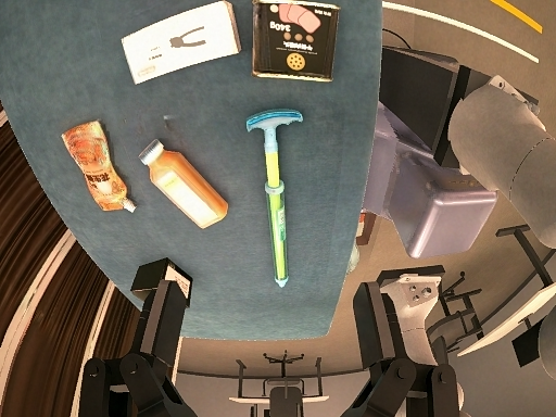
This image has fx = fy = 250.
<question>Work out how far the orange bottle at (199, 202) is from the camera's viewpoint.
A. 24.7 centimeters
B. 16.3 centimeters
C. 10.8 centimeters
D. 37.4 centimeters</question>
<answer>D.</answer>
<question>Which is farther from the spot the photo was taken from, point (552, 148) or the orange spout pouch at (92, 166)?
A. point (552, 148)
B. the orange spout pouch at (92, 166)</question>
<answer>B.</answer>
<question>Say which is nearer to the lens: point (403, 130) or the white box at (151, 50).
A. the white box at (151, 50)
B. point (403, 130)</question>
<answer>A.</answer>
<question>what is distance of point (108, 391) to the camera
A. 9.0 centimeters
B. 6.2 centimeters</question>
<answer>B.</answer>
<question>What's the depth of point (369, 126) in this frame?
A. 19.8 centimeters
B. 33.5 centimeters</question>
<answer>B.</answer>
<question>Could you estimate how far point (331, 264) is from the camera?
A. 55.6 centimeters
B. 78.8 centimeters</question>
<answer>A.</answer>
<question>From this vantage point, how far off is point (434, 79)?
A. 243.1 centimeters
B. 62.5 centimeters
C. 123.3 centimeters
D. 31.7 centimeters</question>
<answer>D.</answer>
